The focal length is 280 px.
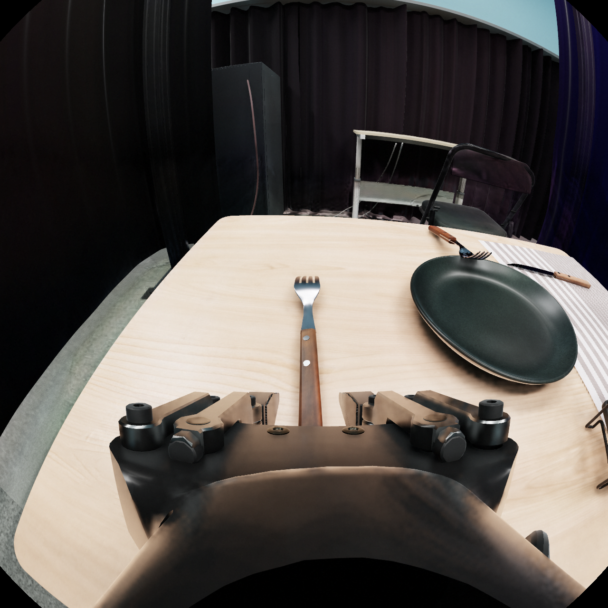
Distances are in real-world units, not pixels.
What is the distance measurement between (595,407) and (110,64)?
1.736 metres

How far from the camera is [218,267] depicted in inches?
13.96

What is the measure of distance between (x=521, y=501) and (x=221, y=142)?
1650 mm

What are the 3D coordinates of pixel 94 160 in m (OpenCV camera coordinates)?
(-0.887, -0.606, 0.822)

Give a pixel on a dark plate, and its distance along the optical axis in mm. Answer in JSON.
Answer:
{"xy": [454, 292], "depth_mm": 290}

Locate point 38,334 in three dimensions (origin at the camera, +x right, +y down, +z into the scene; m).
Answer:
(-0.948, 0.108, 0.661)

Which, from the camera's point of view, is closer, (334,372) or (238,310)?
(334,372)

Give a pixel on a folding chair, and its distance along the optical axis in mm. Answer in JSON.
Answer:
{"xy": [494, 171], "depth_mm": 747}

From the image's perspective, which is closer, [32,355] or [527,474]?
[527,474]

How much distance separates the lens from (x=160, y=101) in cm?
85.3

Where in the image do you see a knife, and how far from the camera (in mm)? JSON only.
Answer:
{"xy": [563, 278], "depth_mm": 333}

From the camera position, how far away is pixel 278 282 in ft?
1.060

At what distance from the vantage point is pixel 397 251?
0.391m

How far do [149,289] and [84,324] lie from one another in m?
0.429

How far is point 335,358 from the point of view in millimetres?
231

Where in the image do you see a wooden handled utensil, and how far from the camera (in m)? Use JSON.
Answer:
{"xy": [310, 377], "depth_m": 0.197}

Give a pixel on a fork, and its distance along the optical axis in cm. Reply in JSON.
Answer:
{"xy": [466, 255], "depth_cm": 32.4}

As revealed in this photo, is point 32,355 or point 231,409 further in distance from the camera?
point 32,355

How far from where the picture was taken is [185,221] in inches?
52.22

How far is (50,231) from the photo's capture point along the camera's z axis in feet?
2.206

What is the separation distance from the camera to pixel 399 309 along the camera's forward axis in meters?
0.282

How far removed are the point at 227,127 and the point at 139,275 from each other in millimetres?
1022
